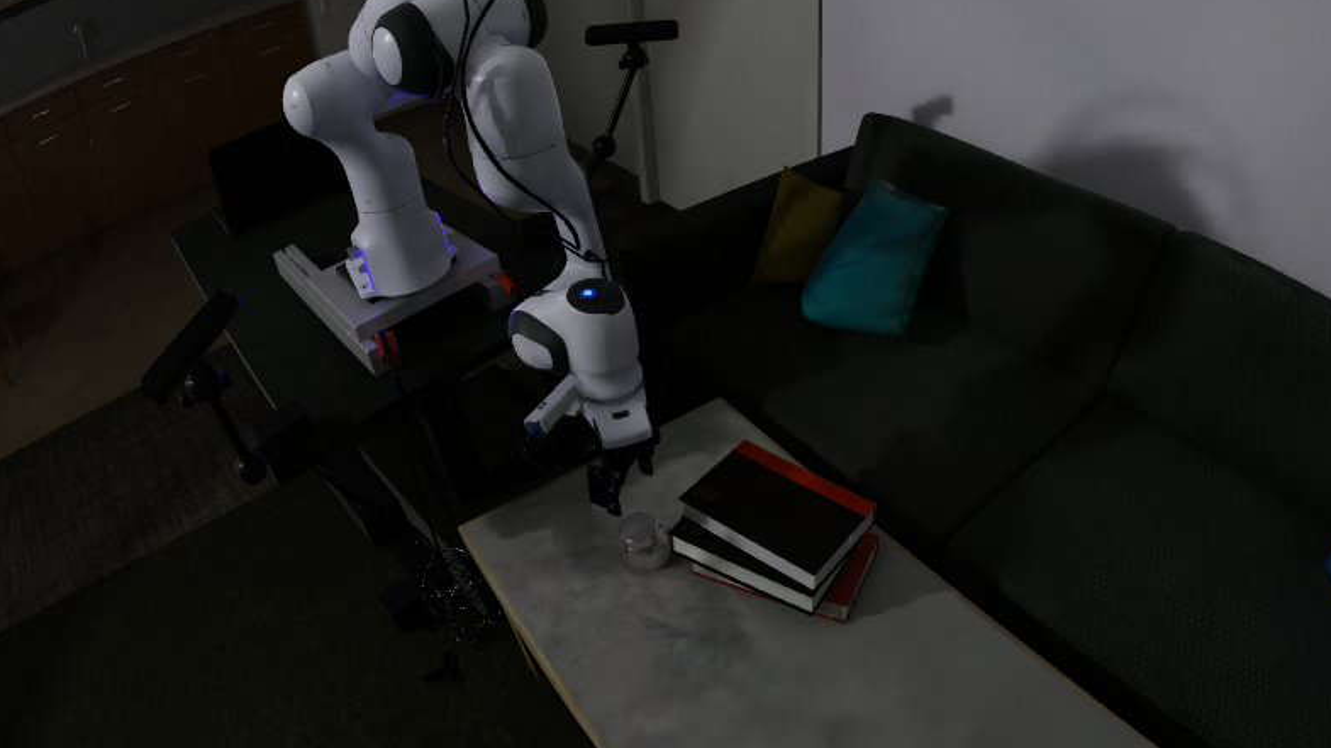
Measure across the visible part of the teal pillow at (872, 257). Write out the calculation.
True size ≈ 21.1 cm
Edges: (830, 243), (923, 275)
Size in the image = sqrt((923 - 830)^2 + (275 - 243)^2) = 98 px
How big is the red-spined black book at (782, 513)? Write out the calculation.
True size ≈ 24.4 cm
Edges: (708, 471), (850, 552)
Size in the image = sqrt((850 - 708)^2 + (552 - 471)^2) = 163 px
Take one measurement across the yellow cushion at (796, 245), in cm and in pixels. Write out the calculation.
True size ≈ 23.9 cm
Edges: (785, 283), (815, 183)
Size in the image = sqrt((815 - 785)^2 + (283 - 183)^2) = 104 px
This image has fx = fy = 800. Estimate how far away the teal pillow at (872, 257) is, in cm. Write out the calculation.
Depth = focal length * true size / size in the image = 800 * 21.1 / 98 = 172.2 cm
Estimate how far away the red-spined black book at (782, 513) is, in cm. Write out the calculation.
Depth = focal length * true size / size in the image = 800 * 24.4 / 163 = 119.8 cm
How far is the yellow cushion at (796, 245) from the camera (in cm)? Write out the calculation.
Depth = focal length * true size / size in the image = 800 * 23.9 / 104 = 183.8 cm
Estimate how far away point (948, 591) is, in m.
1.146
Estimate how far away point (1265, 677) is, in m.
0.996
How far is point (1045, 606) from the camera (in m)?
1.156
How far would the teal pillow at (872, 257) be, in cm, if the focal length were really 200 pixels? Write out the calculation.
Depth = focal length * true size / size in the image = 200 * 21.1 / 98 = 43.1 cm
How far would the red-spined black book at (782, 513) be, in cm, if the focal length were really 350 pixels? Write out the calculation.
Depth = focal length * true size / size in the image = 350 * 24.4 / 163 = 52.4 cm
